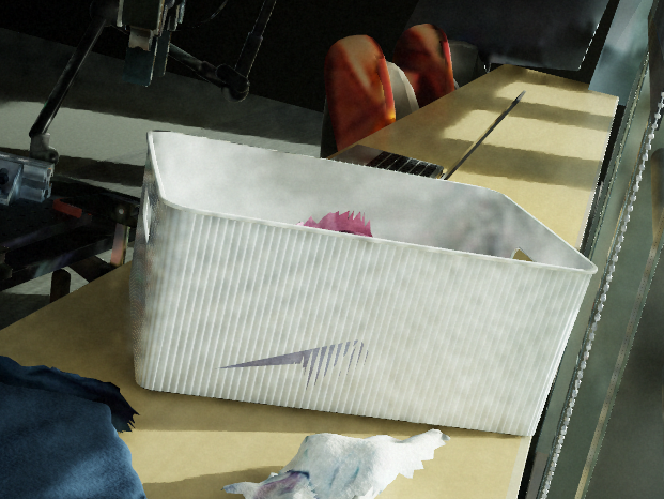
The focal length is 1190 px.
1. What is the true 3D distance from the white plastic laundry basket @ [245, 280] to the white cloth @ [368, 467]?
A: 116 mm
B: 207 mm
C: 65 mm
D: 36 mm
B
2. What is the true 3D distance from the spot at pixel [238, 398] to the spot at pixel [170, 49]?
A: 733 mm
B: 1463 mm
A
3. What is the true 3D distance from the spot at pixel [557, 282] to the spot at pixel [330, 323]?
A: 196 mm
B: 114 mm
A
